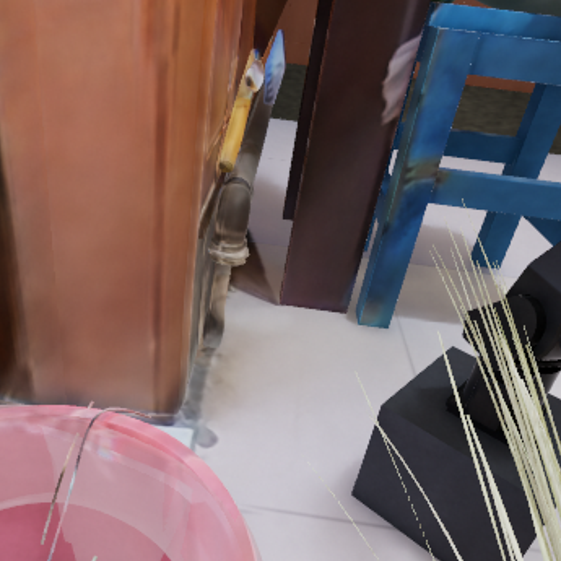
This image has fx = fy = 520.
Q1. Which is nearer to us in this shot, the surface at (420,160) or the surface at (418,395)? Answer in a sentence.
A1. In this photo, of the surface at (420,160) and the surface at (418,395), the one closer to the camera is the surface at (418,395).

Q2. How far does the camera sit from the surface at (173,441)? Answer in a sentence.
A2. In camera coordinates, the surface at (173,441) has a depth of 28.3 cm.

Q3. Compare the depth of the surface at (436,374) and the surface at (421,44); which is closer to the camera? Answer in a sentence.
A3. Between the surface at (421,44) and the surface at (436,374), the nearer to the camera turns out to be the surface at (436,374).

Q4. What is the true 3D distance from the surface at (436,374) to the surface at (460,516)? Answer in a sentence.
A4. Between the surface at (436,374) and the surface at (460,516), the distance is 12.6 cm.

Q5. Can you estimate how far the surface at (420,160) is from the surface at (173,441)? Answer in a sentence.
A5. Going straight from the surface at (173,441) to the surface at (420,160) covers 51.1 cm.

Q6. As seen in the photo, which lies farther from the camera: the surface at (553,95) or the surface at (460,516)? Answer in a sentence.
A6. For the surface at (553,95) versus the surface at (460,516), the deeper object is the surface at (553,95).

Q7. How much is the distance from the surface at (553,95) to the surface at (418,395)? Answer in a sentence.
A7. The 3D distance between the surface at (553,95) and the surface at (418,395) comes to 66.4 cm.

